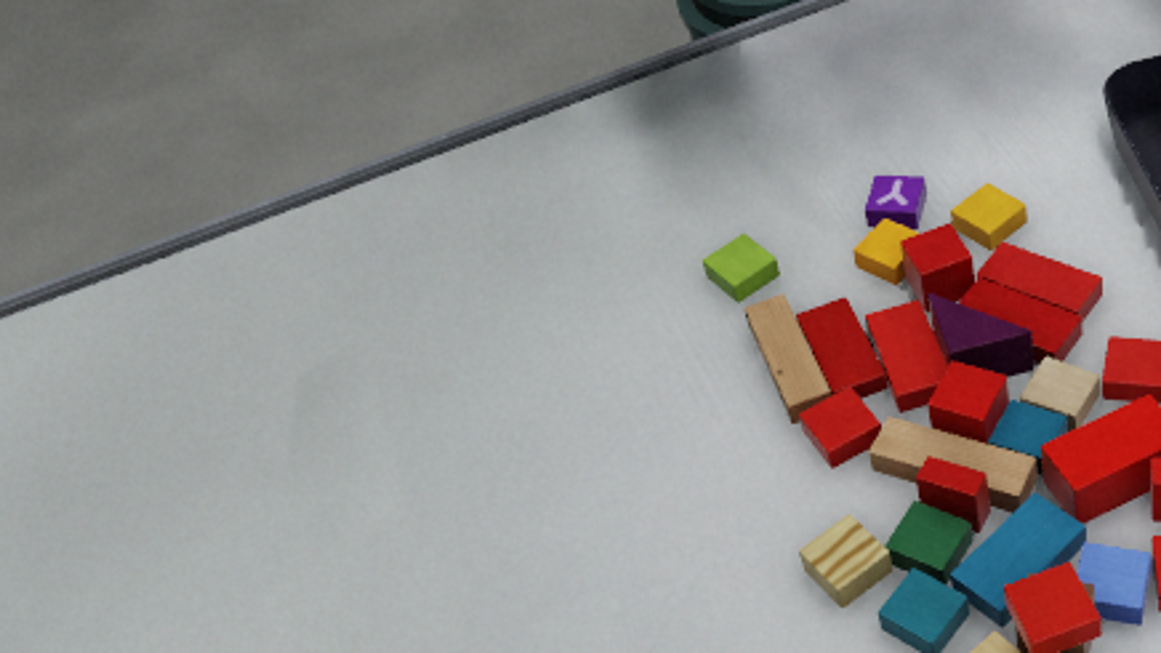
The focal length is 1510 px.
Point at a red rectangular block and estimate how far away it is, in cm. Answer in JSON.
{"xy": [1063, 278], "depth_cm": 77.0}
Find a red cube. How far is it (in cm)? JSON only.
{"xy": [973, 387], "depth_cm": 70.8}
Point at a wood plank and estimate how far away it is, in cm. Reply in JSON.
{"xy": [786, 374], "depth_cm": 75.2}
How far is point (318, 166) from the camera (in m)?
2.204
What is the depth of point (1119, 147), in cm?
83.6
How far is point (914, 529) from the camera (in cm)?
67.5
